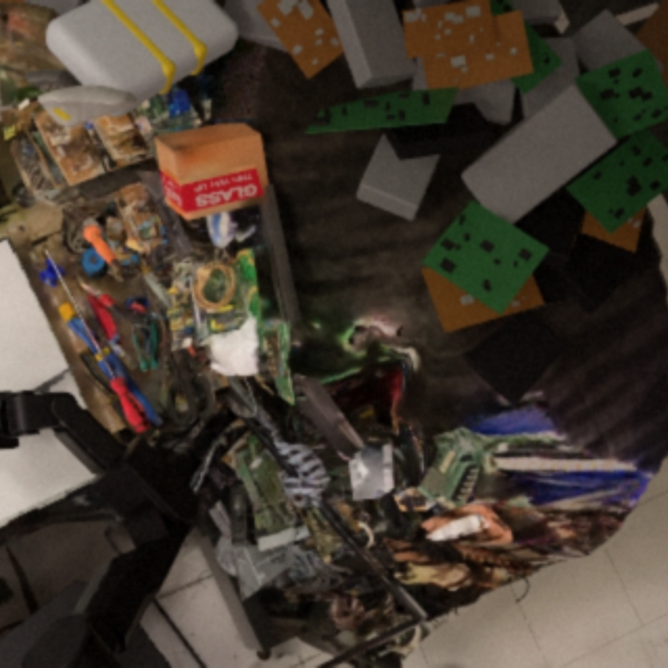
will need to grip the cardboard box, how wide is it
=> 0.19 metres.
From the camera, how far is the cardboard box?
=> 1.84 metres.
